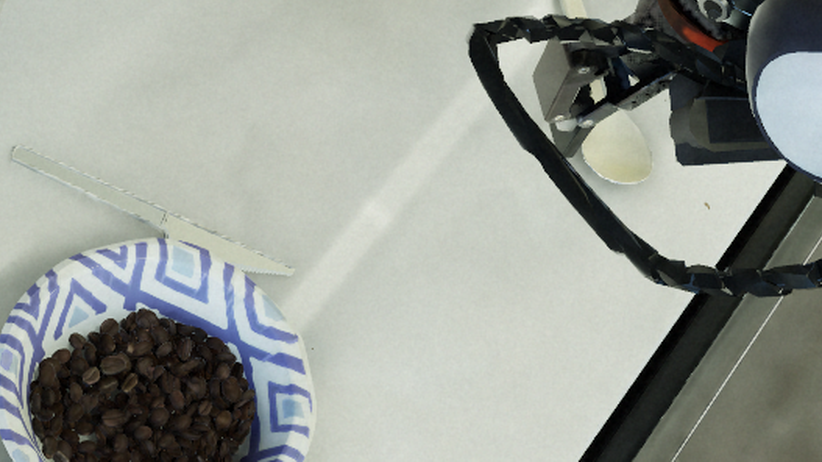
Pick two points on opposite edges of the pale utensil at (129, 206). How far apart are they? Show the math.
Actual span ≈ 14.3 cm
Edges: (12, 153), (277, 274)
Span in pixels = sqrt((277 - 12)^2 + (274 - 153)^2) = 291 px
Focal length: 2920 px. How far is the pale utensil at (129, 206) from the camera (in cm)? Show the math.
Distance = focal length * actual span / span in pixels = 2920 * 14.3 / 291 = 143.5 cm
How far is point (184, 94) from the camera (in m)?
1.485
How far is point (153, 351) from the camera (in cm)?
139.7
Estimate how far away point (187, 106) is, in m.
1.482
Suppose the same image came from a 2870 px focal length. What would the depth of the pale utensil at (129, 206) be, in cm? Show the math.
Distance = focal length * actual span / span in pixels = 2870 * 14.3 / 291 = 141.0 cm
